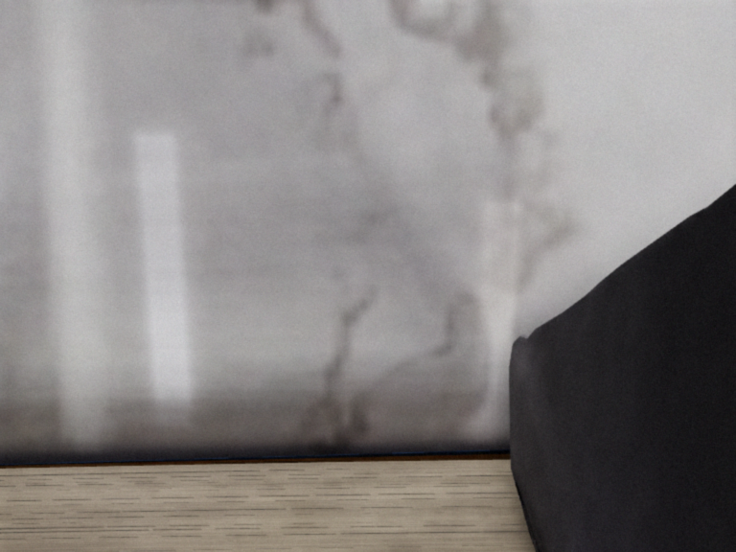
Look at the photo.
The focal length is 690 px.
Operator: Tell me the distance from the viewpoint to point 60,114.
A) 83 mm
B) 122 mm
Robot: A) 83 mm
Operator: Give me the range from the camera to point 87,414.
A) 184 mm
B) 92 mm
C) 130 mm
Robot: B) 92 mm
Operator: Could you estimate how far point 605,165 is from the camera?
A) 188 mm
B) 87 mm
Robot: B) 87 mm
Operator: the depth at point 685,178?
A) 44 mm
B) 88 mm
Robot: B) 88 mm
